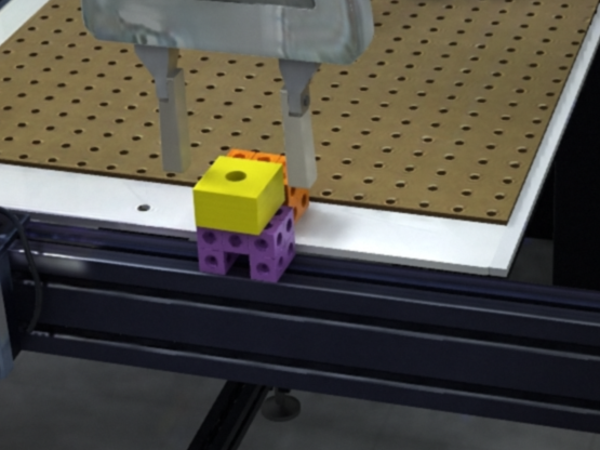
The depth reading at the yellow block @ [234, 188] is 4.4 ft.
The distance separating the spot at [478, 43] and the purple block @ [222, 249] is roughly 1.3 ft.
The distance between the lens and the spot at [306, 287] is 4.5 ft.
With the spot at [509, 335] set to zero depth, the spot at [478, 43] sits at 1.1 ft.
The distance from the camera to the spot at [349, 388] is 4.6 ft.
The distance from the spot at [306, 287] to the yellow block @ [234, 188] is 0.3 ft.
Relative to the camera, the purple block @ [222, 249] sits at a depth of 4.5 ft.
